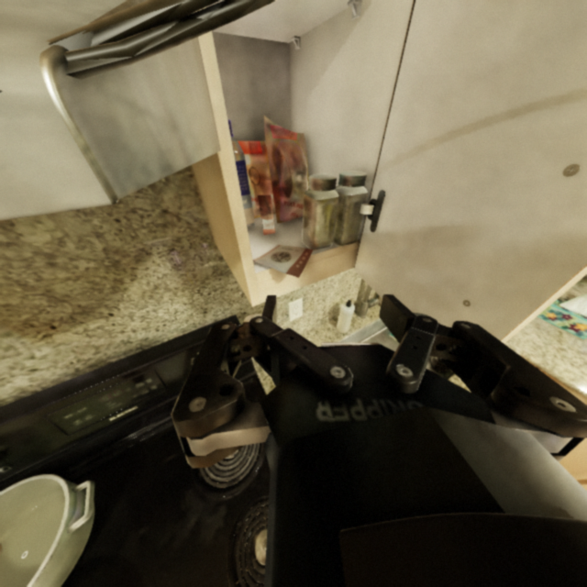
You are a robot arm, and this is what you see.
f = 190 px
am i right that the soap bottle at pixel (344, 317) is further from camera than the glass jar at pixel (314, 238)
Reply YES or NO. YES
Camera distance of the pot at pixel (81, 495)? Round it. roughly 49 centimetres
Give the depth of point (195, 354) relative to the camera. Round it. roughly 59 centimetres
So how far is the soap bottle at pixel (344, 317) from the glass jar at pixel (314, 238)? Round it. roughly 66 centimetres
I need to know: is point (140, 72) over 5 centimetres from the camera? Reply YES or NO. YES
